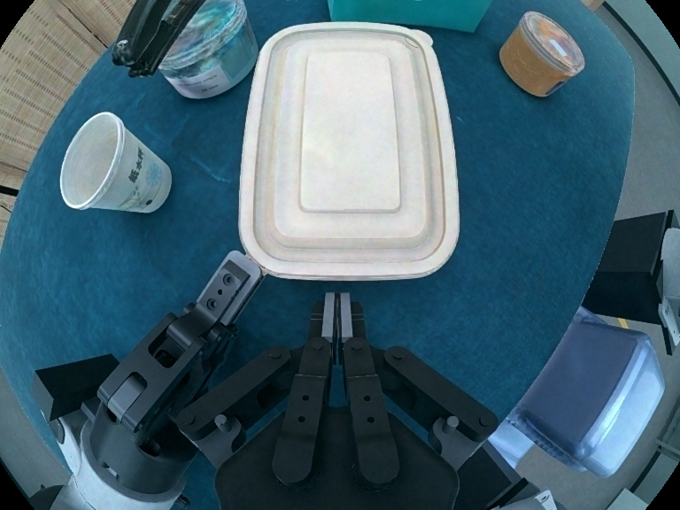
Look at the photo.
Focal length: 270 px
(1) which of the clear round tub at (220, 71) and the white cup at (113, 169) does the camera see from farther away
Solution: clear round tub
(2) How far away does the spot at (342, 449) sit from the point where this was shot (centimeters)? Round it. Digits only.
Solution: 8
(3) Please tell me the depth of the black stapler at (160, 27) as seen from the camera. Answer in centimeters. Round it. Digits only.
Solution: 13
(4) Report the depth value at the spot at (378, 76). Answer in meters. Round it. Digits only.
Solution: 0.15
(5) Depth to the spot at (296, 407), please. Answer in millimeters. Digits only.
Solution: 85
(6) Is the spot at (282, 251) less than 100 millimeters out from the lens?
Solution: No
